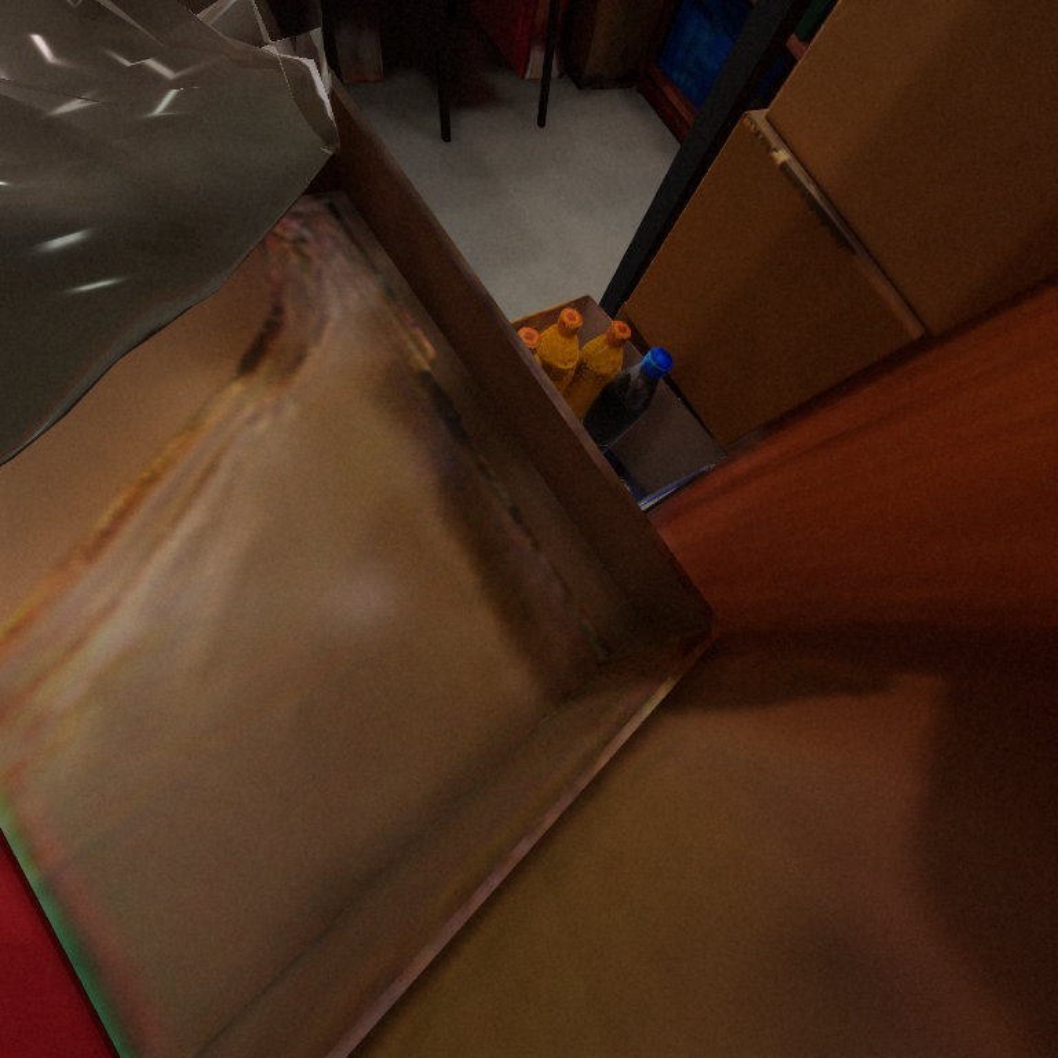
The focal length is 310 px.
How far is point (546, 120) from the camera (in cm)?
100.6
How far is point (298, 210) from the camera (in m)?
0.142
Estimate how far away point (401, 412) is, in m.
0.133
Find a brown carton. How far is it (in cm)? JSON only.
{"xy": [759, 239], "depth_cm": 36.8}
